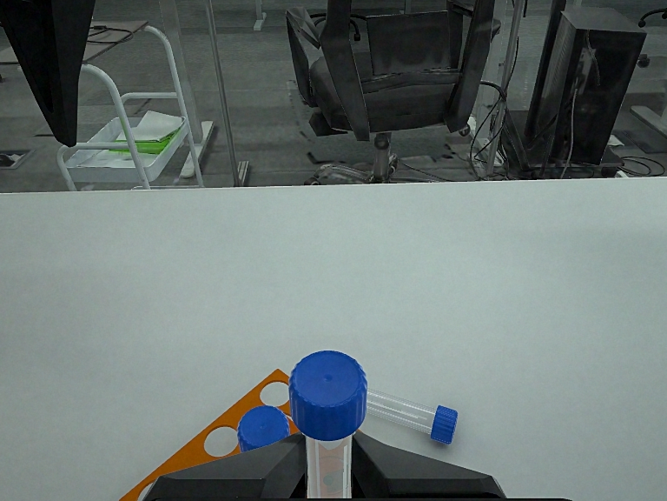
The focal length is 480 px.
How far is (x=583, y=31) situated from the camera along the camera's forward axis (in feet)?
5.390

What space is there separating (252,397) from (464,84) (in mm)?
1239

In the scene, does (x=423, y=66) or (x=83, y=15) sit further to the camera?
(x=423, y=66)

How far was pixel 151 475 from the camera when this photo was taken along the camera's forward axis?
0.231 metres

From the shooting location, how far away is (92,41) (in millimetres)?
1295

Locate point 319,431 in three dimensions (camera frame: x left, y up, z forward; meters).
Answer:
(0.004, -0.047, 0.124)

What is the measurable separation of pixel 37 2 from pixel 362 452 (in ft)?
0.626

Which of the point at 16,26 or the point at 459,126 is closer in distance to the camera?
the point at 16,26

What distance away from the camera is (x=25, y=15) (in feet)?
0.669

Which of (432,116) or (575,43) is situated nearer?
(432,116)

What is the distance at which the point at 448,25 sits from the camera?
1197 mm

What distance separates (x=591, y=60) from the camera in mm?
1696

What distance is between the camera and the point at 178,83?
158.3 cm

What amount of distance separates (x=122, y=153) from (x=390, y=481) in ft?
5.277

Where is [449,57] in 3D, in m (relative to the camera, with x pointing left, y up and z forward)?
(-0.301, 0.500, 1.246)

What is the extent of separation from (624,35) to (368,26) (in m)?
1.035

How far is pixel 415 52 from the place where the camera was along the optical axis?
3.994ft
